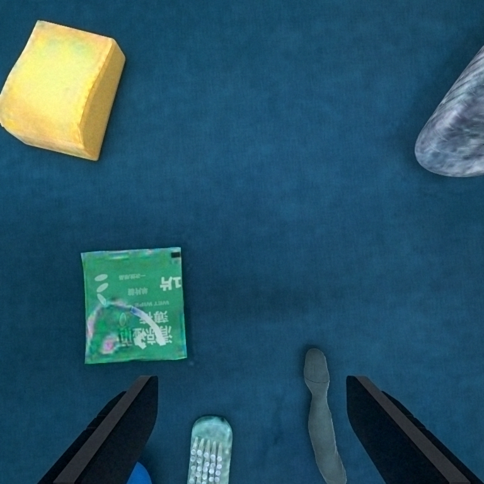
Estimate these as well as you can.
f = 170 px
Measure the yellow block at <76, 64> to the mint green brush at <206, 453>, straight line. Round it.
~34 centimeters
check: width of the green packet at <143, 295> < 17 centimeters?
Yes
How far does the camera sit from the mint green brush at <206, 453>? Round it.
~14 centimeters
